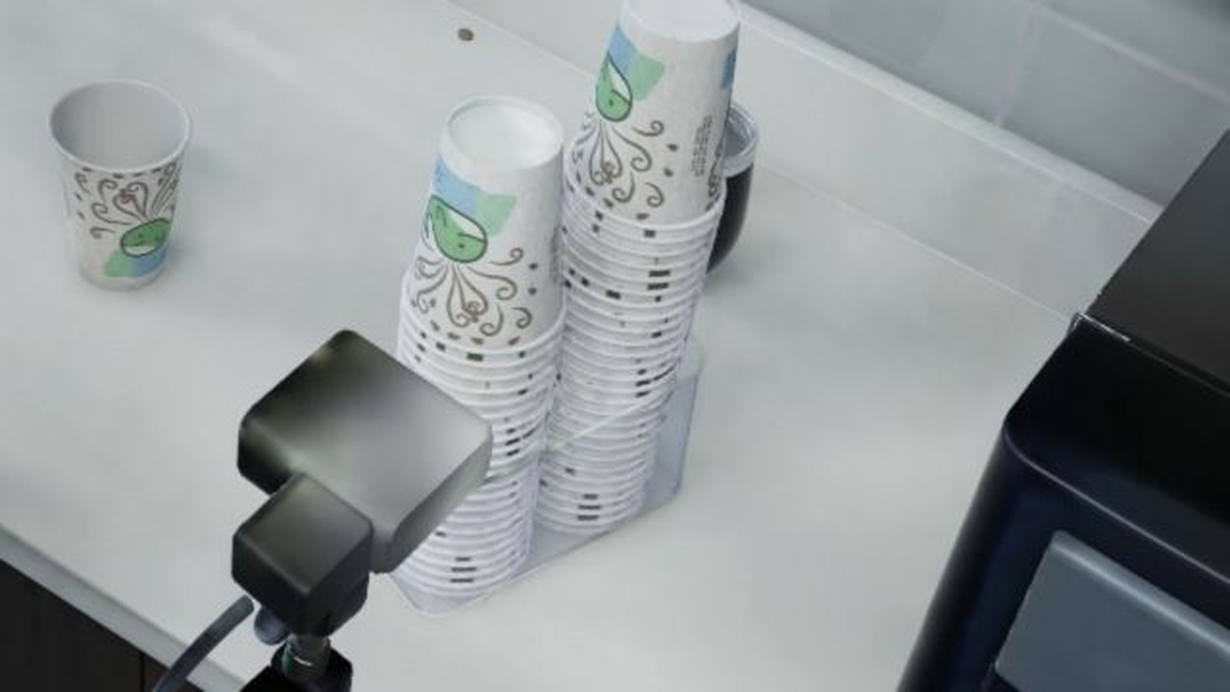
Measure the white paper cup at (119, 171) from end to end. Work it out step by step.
Physical size: about 13.5 cm
Edges: (119, 79), (119, 291)
Apparent size = 291 - 79 = 212 px
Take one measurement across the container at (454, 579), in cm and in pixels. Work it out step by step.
Physical size: about 20.2 cm
Edges: (412, 607), (693, 408)
Apparent size = sqrt((693 - 412)^2 + (607 - 408)^2) = 344 px
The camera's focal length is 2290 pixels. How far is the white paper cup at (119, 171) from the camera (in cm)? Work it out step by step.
Distance = focal length * physical size / apparent size = 2290 * 13.5 / 212 = 145.8 cm
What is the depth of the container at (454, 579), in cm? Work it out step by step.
Distance = focal length * physical size / apparent size = 2290 * 20.2 / 344 = 134.5 cm
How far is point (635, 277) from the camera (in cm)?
124.2
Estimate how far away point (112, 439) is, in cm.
138.4
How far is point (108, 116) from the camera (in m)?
1.456
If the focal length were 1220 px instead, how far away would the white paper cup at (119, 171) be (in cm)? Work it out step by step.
Distance = focal length * physical size / apparent size = 1220 * 13.5 / 212 = 77.7 cm
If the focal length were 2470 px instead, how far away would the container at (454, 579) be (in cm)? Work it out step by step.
Distance = focal length * physical size / apparent size = 2470 * 20.2 / 344 = 145.0 cm
